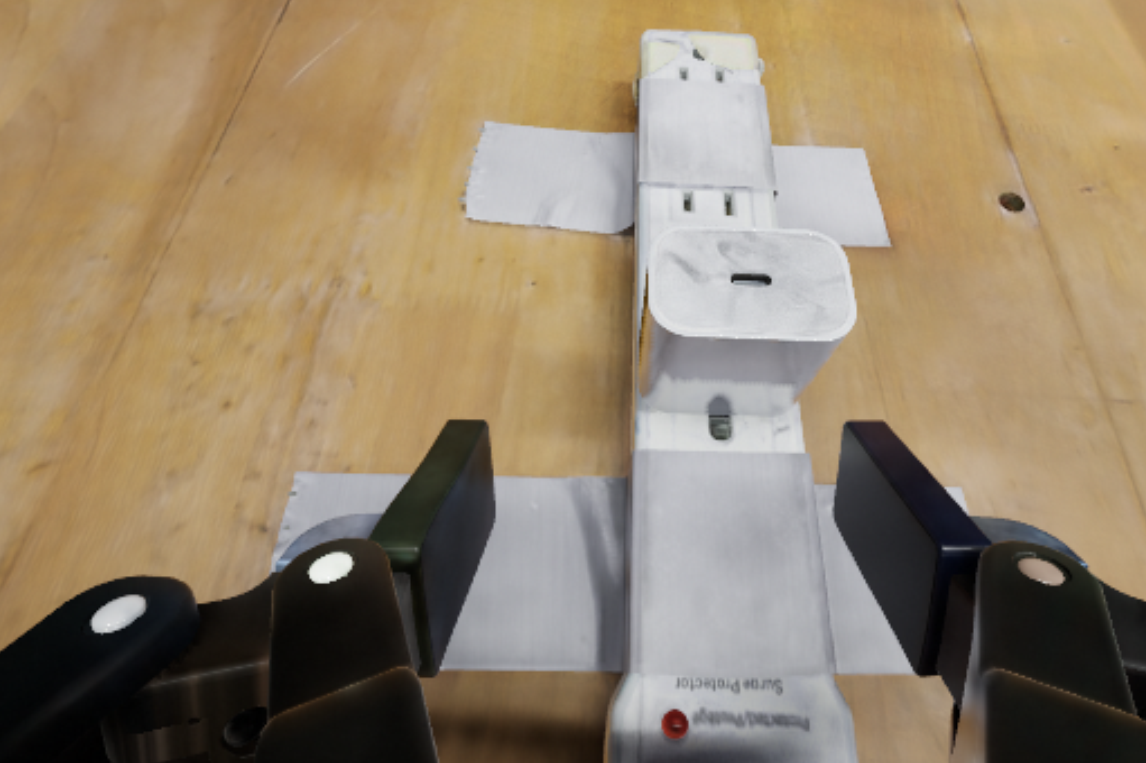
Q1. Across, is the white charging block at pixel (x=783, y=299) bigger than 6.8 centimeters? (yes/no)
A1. No

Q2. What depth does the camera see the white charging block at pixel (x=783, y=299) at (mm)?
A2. 122 millimeters

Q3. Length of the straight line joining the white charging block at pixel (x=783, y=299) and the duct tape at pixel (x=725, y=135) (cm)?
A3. 9.7 centimeters

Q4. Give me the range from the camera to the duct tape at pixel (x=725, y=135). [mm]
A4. 200 millimeters

